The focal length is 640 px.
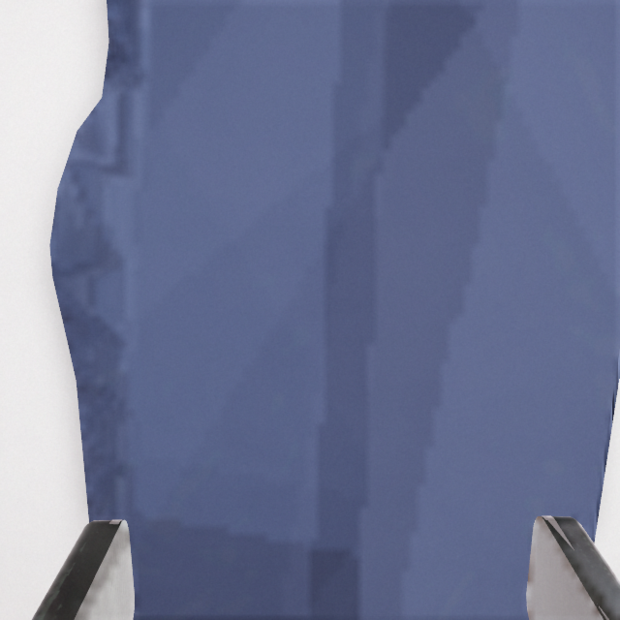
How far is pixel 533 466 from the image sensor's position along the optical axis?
274 millimetres

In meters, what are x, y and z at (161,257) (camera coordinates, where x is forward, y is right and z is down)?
(0.245, -0.056, -0.020)

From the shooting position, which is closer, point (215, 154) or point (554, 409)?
point (215, 154)

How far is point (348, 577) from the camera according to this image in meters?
0.28

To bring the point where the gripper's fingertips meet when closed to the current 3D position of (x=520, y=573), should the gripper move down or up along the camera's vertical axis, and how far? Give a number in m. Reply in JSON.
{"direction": "down", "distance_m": 0.074}

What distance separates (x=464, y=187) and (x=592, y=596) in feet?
0.57

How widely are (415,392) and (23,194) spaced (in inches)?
6.91

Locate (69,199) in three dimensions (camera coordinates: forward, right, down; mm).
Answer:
(239, -89, -41)

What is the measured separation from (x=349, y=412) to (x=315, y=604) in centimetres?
9.3

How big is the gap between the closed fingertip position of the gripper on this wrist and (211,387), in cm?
14.1

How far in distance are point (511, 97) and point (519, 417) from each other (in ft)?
0.42

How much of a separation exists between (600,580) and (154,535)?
8.62 inches

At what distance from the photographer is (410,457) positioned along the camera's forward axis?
0.27 metres

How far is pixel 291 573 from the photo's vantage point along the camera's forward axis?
0.919 feet

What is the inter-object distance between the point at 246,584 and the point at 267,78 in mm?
209

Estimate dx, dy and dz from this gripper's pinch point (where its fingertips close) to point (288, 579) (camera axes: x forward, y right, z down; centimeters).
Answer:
(15.7, -1.3, 7.4)

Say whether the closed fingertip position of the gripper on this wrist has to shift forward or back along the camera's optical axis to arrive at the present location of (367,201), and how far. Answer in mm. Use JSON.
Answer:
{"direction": "forward", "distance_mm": 115}

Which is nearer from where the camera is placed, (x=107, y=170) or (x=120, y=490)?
(x=107, y=170)

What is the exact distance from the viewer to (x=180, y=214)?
0.24 metres

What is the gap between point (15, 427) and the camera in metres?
0.28

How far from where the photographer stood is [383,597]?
284mm

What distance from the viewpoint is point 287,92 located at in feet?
0.75

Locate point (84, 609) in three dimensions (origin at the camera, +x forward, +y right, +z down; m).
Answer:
(0.092, -0.032, 0.043)

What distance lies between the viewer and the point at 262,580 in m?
0.28

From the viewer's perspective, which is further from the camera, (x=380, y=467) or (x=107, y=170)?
(x=380, y=467)
